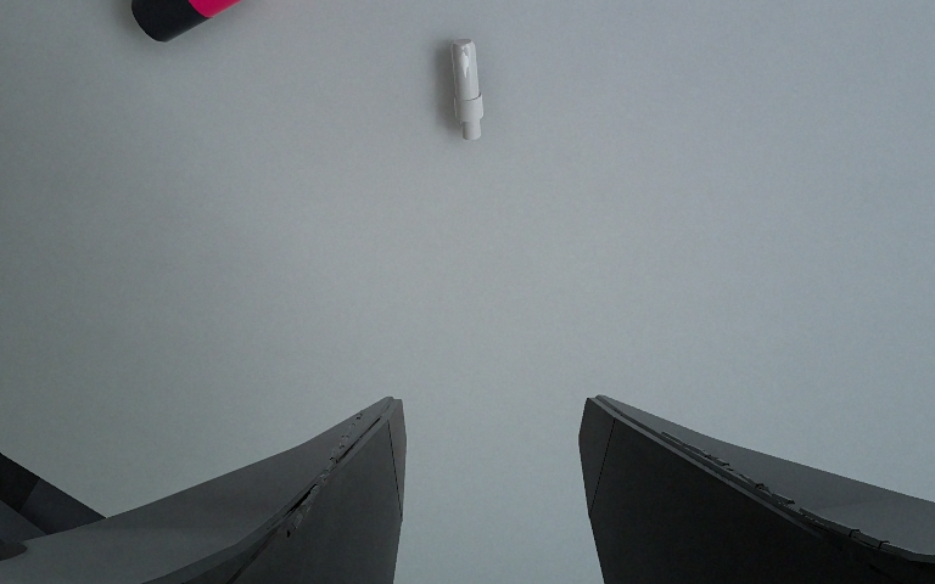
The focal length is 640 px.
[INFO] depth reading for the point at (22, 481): 0.308 m
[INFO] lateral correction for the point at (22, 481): left
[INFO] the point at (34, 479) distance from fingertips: 0.303 m
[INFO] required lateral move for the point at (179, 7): left
